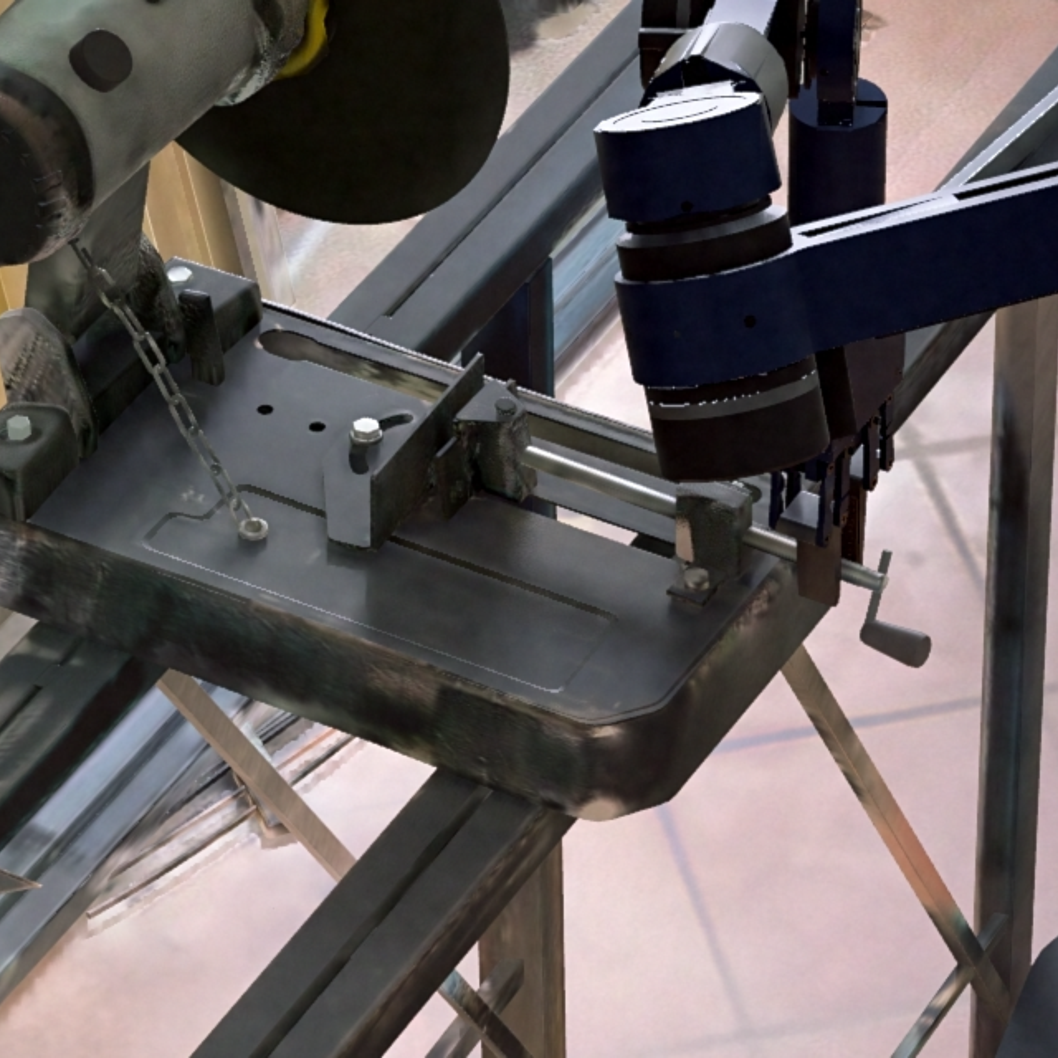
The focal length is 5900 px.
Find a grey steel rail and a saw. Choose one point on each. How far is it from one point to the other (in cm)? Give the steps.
Grey steel rail: at (349, 971), depth ≈ 294.2 cm
Saw: at (392, 538), depth ≈ 311.9 cm
Offset in the image plane ≈ 21.7 cm
Depth offset = 311.9 - 294.2 = 17.7 cm
Distance = sqrt(offset in the image plane^2 + depth offset^2) = sqrt(21.7^2 + 17.7^2) = 28.0 cm
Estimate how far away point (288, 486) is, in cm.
315.7
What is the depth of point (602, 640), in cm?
304.5
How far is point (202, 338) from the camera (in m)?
3.213
